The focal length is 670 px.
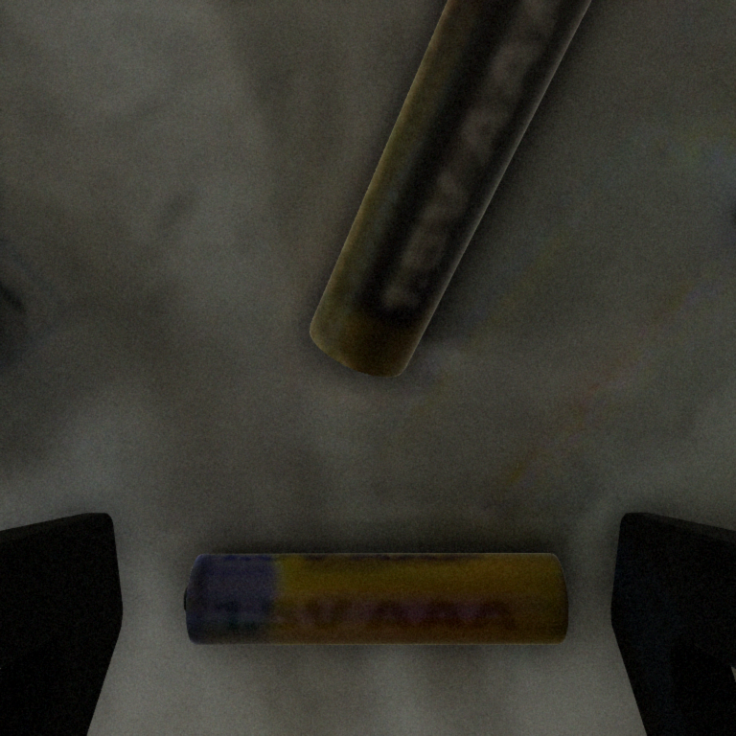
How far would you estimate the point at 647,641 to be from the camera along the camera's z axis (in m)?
0.068

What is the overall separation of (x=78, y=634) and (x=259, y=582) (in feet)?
0.063

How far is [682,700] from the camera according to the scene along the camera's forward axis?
0.202ft

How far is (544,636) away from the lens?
7.6cm

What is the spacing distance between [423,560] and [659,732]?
0.029m

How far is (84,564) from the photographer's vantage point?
68 millimetres

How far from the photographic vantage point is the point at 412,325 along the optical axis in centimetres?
6.1

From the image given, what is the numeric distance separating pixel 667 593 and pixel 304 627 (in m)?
0.038

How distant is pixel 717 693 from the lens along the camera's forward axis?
6.2 cm

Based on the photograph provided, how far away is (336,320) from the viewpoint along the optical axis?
0.061 m

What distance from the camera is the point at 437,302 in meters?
0.062

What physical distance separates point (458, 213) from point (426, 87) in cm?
1.0

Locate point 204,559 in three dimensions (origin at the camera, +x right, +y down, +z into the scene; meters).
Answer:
(-0.019, 0.022, 0.079)

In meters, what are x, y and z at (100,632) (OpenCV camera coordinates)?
(-0.029, 0.028, 0.072)

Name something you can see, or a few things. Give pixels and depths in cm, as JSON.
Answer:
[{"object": "yellow battery", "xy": [325, 607], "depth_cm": 7.5}]
